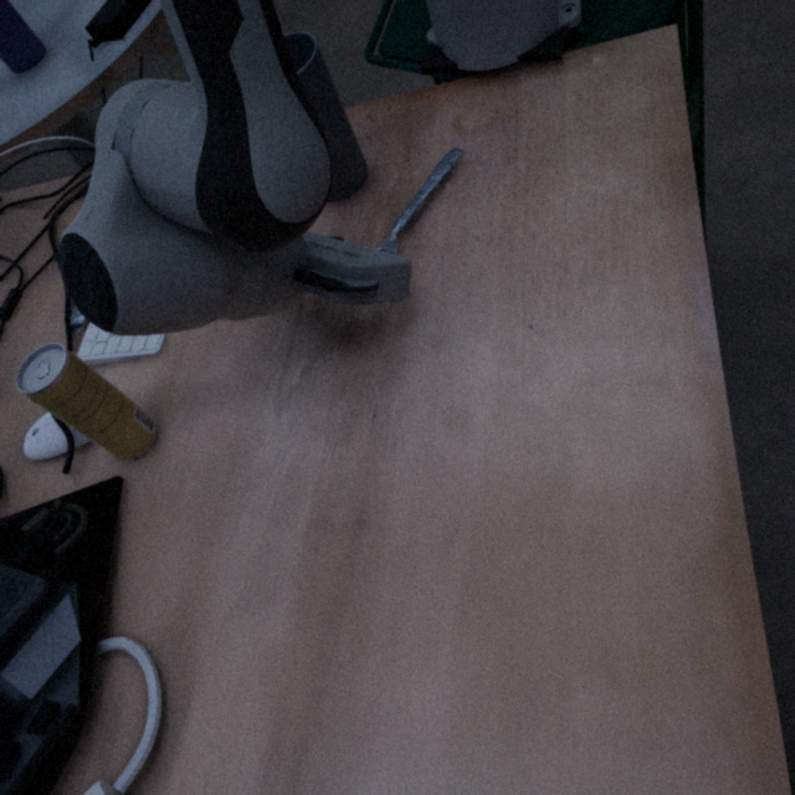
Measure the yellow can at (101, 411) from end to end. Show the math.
Physical size ≈ 13.7 cm
Endpoints: (26, 357), (149, 446)
Size in the image = √((149 − 26)² + (446 − 357)²) = 152 px
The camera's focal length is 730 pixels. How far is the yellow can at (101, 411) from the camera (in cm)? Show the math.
Depth = focal length × physical size / size in the image = 730 × 13.7 / 152 = 65.8 cm
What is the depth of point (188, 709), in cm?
56.1
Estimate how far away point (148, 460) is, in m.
0.71
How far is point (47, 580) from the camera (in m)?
0.64
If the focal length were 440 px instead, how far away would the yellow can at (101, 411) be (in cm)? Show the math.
Depth = focal length × physical size / size in the image = 440 × 13.7 / 152 = 39.7 cm
